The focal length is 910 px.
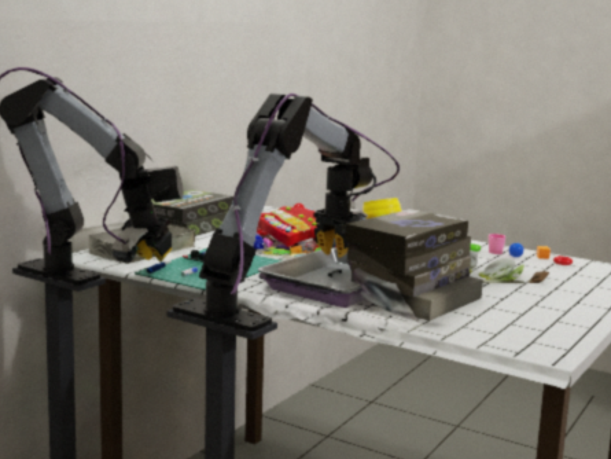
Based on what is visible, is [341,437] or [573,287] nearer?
[573,287]

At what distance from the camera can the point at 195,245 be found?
232.5cm

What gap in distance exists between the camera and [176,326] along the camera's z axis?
2677mm

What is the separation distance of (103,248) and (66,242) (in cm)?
18.5

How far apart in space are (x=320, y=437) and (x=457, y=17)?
5.912ft

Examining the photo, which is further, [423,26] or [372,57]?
[423,26]

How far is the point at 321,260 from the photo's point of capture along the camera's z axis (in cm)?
215.8

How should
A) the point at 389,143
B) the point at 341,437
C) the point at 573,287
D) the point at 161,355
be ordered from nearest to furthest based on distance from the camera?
1. the point at 573,287
2. the point at 161,355
3. the point at 341,437
4. the point at 389,143

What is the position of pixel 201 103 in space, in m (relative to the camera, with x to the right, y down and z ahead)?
(-0.300, -0.361, 2.617)

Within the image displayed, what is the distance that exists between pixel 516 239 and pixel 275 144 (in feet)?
7.26

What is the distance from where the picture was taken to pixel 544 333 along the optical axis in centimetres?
176.8

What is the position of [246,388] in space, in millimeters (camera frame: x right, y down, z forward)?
(-189, 506, 2910)

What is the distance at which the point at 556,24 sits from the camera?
11.573ft

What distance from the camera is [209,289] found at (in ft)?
5.68

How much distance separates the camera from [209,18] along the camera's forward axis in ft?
8.50

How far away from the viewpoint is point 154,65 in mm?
2423

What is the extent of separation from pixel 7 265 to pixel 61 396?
32.7cm
